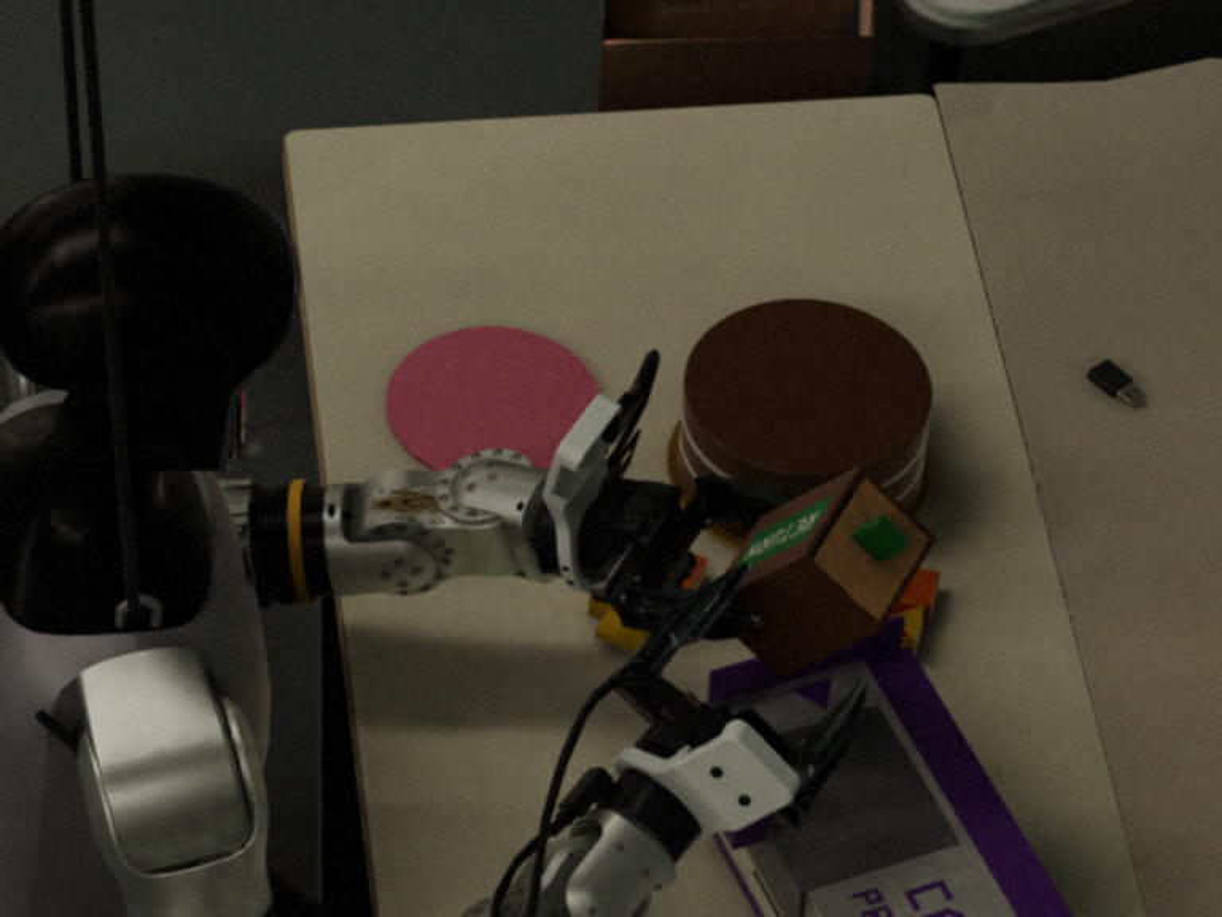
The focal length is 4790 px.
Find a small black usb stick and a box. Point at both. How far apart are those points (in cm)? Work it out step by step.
Small black usb stick: pixel (1120, 382), depth ≈ 279.2 cm
Box: pixel (869, 543), depth ≈ 239.3 cm
Gap across the image ≈ 18.9 cm
Depth gap = 279.2 - 239.3 = 39.9 cm
Straight-line distance = √(gap across the image² + depth gap²) = √(18.9² + 39.9²) = 44.1 cm
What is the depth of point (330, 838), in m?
3.333
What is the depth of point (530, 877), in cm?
233.8
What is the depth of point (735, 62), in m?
3.647
